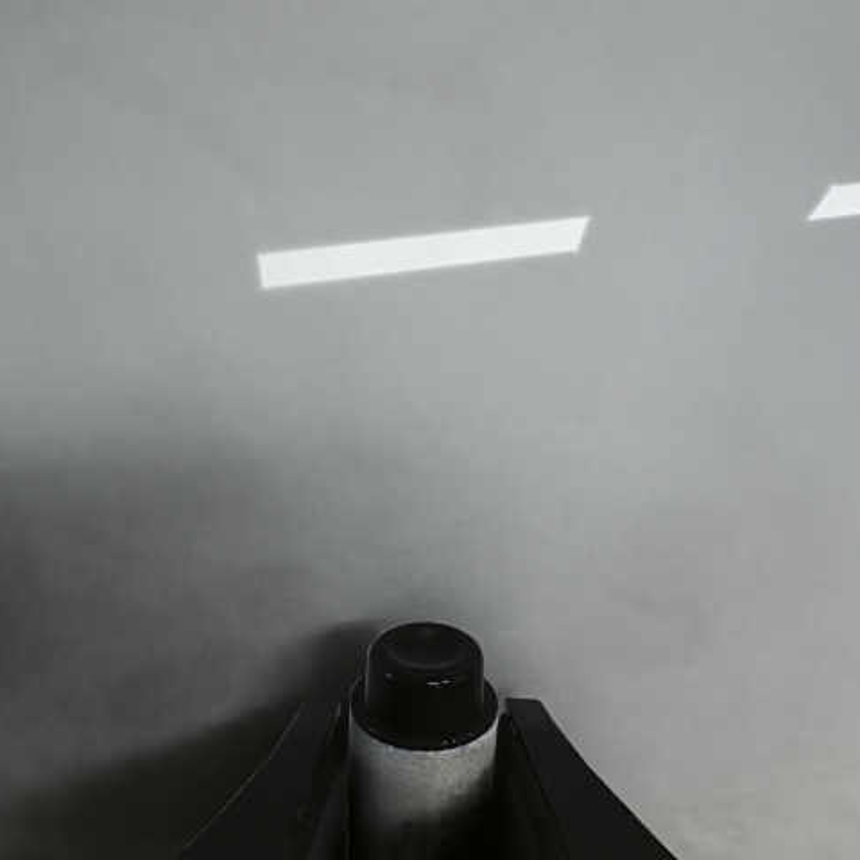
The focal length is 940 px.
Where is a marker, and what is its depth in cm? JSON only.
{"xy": [438, 758], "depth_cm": 9.6}
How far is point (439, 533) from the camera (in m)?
0.119
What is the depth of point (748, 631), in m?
0.134
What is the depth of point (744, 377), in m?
0.121
